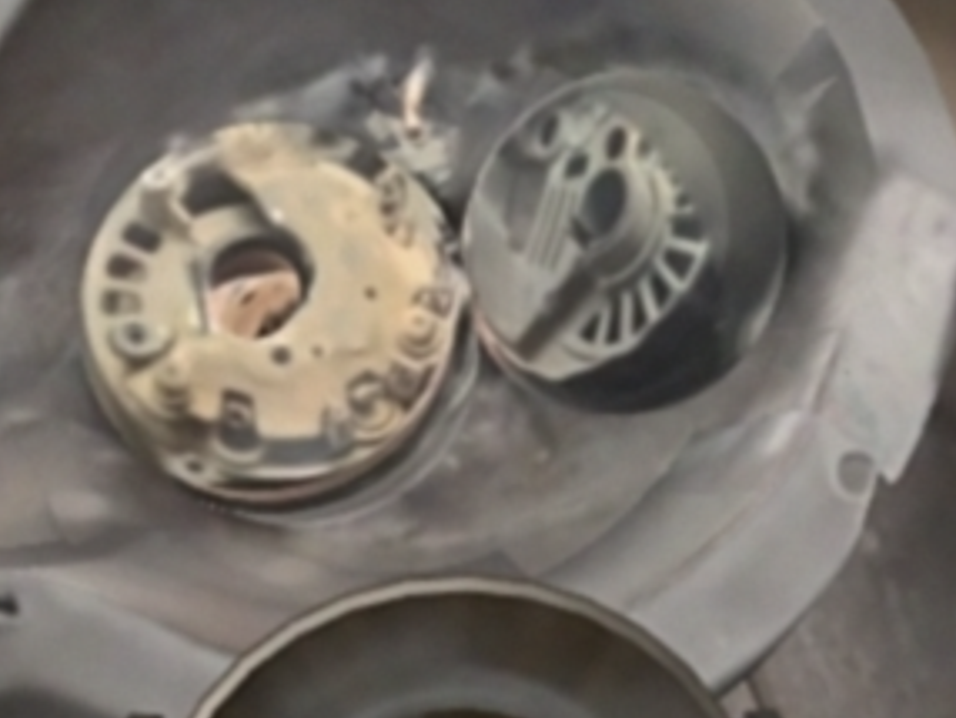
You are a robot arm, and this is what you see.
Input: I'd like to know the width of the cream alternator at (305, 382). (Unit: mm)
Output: Something like 119 millimetres.
